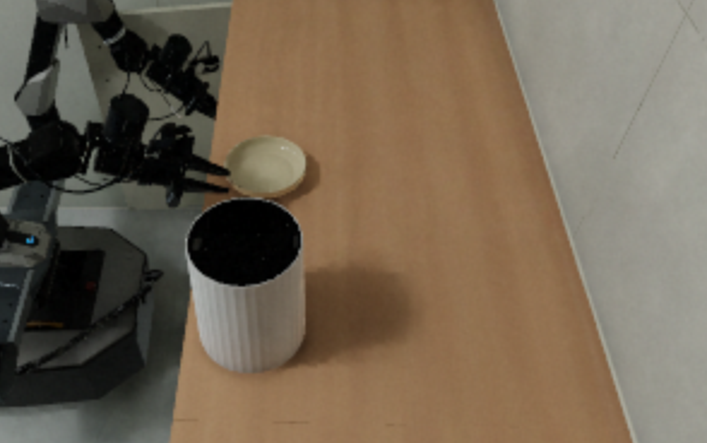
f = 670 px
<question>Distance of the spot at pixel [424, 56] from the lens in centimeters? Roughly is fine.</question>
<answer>142 cm</answer>
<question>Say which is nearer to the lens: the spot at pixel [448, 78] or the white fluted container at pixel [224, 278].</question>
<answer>the white fluted container at pixel [224, 278]</answer>
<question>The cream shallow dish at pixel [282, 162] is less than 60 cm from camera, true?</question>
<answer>no</answer>
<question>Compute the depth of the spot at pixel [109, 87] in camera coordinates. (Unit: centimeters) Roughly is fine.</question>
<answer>165 cm</answer>
